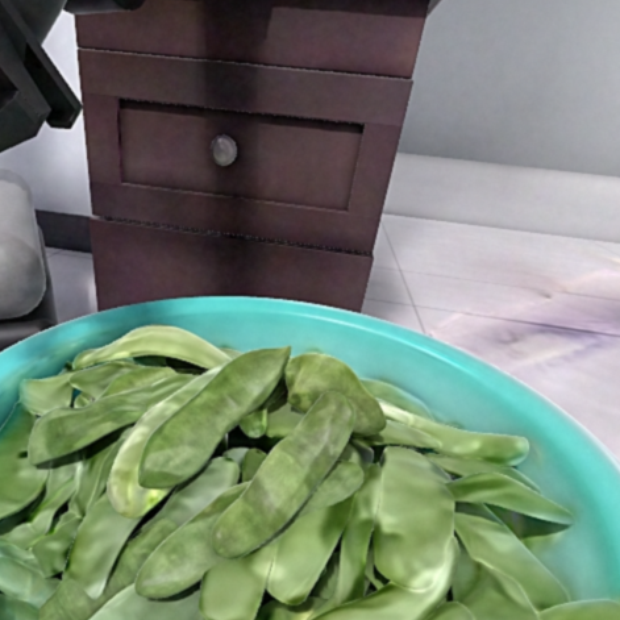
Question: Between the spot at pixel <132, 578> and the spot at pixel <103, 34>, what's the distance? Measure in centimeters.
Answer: 56.3cm.

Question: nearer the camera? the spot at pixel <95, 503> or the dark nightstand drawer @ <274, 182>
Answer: The spot at pixel <95, 503>.

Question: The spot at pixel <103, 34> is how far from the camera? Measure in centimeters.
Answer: 52.0cm.

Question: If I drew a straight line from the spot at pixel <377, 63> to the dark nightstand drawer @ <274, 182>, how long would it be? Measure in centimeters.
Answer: 15.3cm.

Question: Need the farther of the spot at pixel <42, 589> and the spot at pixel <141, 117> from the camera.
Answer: The spot at pixel <141, 117>.

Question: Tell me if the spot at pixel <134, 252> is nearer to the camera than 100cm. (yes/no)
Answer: Yes.

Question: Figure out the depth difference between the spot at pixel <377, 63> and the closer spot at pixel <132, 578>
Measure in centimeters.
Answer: 35.1cm.

